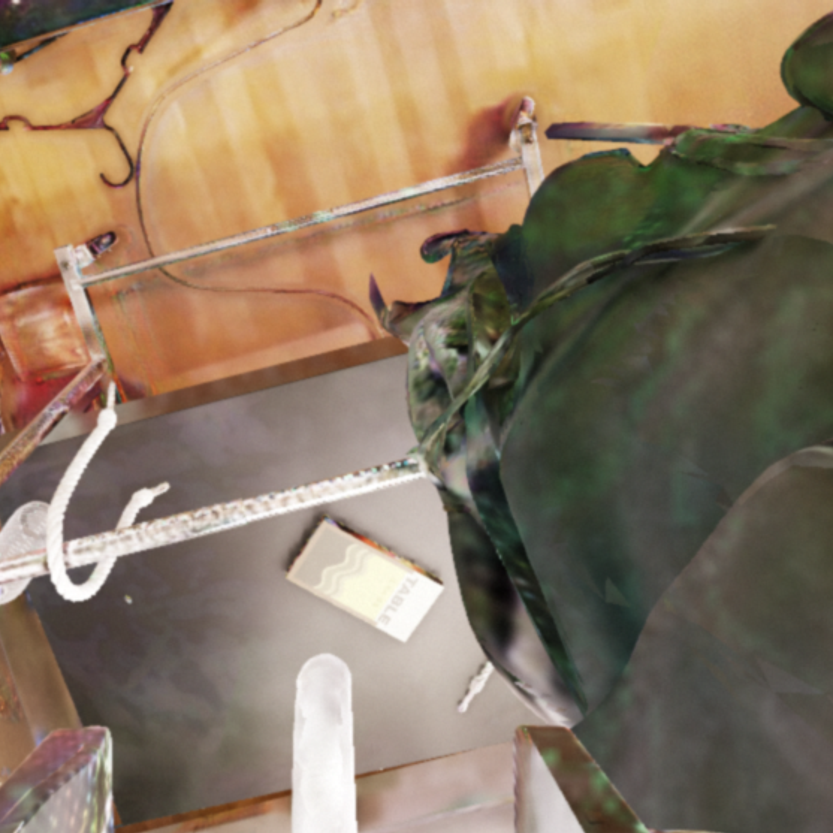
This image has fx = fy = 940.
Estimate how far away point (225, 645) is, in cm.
122.8
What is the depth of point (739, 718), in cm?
32.1
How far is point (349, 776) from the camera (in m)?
0.109
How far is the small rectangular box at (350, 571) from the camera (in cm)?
120.2
